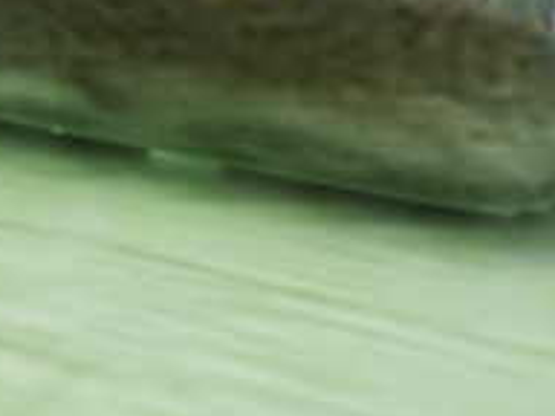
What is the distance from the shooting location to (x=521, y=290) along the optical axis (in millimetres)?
129

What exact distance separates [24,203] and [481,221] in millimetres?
42

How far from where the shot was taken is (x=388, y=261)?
132 mm

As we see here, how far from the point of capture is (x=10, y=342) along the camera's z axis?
0.105 metres

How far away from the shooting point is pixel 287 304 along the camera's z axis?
0.390 feet

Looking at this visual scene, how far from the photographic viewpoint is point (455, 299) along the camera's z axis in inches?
4.93

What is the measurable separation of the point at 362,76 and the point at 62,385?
0.132 feet

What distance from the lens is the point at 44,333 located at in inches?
4.22

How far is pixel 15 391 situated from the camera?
0.322ft

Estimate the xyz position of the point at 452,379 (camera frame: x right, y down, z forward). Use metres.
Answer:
(0.012, 0.012, 0.110)

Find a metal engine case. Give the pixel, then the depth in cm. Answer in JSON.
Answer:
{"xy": [507, 7], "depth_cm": 12.1}

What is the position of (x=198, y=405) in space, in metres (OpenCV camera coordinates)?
(-0.005, 0.012, 0.100)

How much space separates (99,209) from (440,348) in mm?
34

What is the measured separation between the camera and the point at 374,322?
0.387 feet
